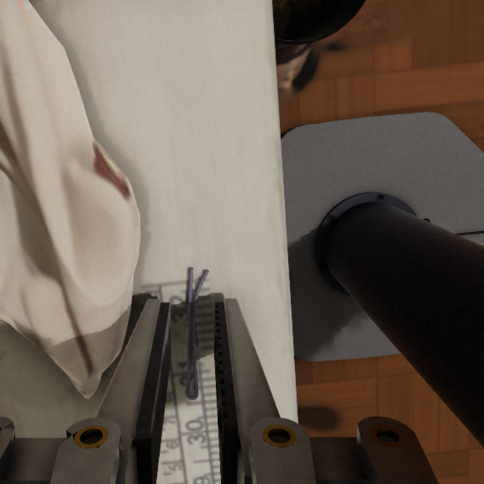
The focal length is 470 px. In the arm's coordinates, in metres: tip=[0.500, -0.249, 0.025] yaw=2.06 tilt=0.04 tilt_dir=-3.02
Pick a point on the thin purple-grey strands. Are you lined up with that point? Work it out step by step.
Thin purple-grey strands: at (191, 341)
Spot straight below the gripper: (192, 320)
Offset right in the image ≈ -0.001 m
Offset up in the image ≈ -0.008 m
Image right, in the arm's axes = (cos(yaw), sin(yaw)) = (cos(2.06), sin(2.06)) = (-0.470, 0.883)
Image up, in the arm's axes = (-sin(yaw), cos(yaw)) = (-0.883, -0.470)
Move = offset right × image right + offset up × image up = -0.001 × (-0.470, 0.883) + (-0.008) × (-0.883, -0.470) = (0.008, 0.003) m
Goal = tip + move = (0.500, -0.249) + (0.008, 0.003) = (0.508, -0.246) m
Length of the move = √(0.008² + 0.003²) = 0.009 m
Lined up (within 0.02 m)? 0.009 < 0.02, so yes
